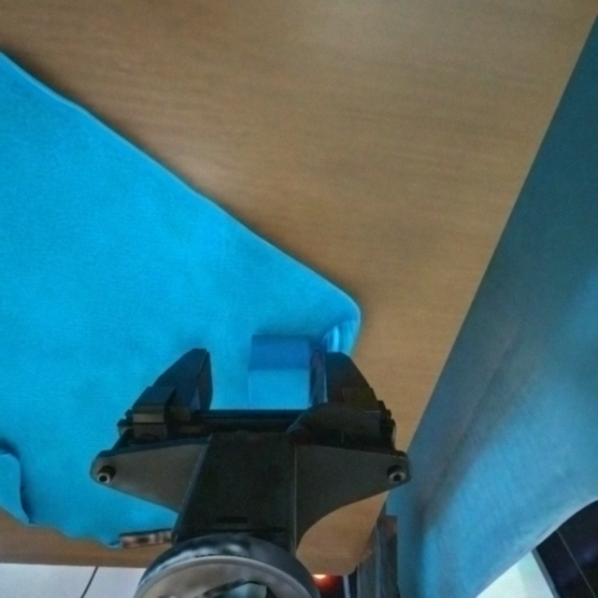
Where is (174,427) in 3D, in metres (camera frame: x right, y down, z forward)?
(-0.044, 0.046, 0.136)

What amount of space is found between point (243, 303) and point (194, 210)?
52 mm

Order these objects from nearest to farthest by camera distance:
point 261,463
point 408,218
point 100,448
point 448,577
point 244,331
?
point 261,463
point 408,218
point 244,331
point 100,448
point 448,577

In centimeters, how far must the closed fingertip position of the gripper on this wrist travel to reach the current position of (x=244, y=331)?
3.1

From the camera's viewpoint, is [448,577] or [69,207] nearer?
[69,207]

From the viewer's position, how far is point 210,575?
0.073m

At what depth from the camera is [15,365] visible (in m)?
0.211

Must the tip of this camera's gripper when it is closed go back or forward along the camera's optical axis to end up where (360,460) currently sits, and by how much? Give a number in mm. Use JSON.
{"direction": "back", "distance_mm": 63}

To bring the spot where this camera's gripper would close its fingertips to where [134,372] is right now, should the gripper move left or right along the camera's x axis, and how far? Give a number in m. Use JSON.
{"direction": "left", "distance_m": 0.077}

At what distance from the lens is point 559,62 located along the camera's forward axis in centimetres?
14.5

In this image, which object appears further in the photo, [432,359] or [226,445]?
[432,359]

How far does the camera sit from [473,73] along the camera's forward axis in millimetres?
147

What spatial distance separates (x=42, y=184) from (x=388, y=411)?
0.557 ft

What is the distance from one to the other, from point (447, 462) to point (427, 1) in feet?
1.071

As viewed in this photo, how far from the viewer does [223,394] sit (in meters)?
0.225

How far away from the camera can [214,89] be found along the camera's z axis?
0.483 ft

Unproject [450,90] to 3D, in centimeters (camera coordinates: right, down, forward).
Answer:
(5.9, -8.2, 14.9)

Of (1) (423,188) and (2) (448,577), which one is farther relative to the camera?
(2) (448,577)

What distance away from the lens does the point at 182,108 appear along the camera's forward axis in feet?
0.494

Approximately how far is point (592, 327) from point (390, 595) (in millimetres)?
289

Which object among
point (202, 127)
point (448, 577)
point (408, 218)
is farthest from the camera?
point (448, 577)

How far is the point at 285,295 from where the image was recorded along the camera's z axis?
0.193 m

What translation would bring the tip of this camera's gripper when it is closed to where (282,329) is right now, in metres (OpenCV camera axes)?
(0.006, -0.019, 0.020)

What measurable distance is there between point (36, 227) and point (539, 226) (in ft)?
0.933

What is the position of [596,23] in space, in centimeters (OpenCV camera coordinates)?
(17.0, -15.7, 21.9)

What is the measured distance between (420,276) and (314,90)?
3.89 inches

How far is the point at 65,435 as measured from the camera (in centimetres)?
24.2
